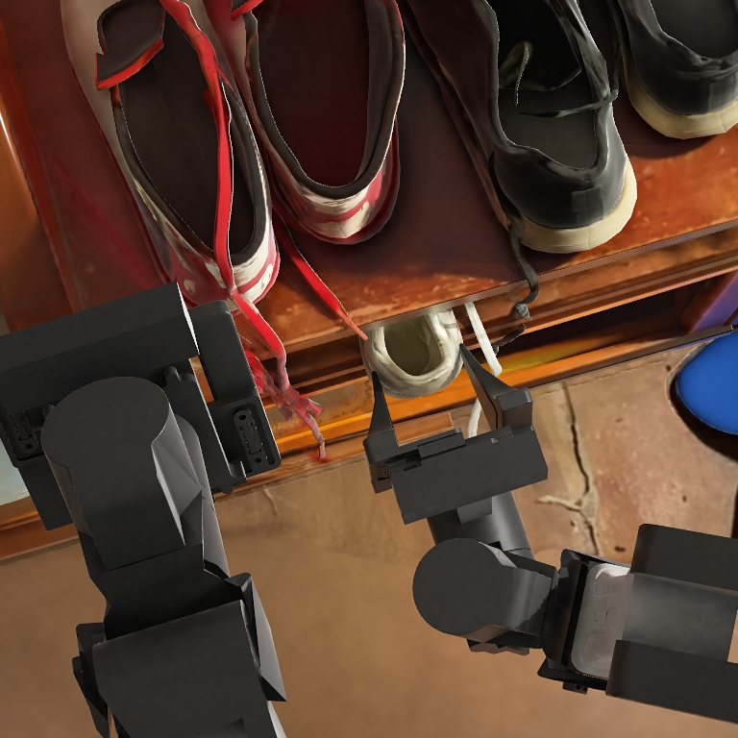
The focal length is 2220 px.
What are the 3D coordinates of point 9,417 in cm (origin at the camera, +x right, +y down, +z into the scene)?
(-17.2, 2.3, 105.9)

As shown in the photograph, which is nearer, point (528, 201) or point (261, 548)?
point (528, 201)

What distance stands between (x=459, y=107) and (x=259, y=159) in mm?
155

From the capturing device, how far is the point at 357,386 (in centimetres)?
172.3

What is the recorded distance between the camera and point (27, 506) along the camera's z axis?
1848 millimetres

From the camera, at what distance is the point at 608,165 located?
1.313m

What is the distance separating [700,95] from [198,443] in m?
0.439

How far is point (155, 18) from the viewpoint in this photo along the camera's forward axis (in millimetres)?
1330

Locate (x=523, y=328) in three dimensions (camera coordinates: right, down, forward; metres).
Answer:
(0.106, -0.028, 1.528)

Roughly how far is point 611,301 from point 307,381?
223 mm

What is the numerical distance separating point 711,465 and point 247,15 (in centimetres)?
89.8

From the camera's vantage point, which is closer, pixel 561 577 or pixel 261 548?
pixel 561 577

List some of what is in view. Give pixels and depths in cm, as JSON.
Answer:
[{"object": "red white sneaker", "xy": [190, 180], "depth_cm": 138.6}]

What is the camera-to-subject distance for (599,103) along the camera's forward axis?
1323 millimetres

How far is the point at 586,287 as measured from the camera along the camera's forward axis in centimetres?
154.5

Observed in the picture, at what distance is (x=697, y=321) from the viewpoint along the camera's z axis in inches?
72.91

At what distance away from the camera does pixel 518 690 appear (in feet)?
6.606
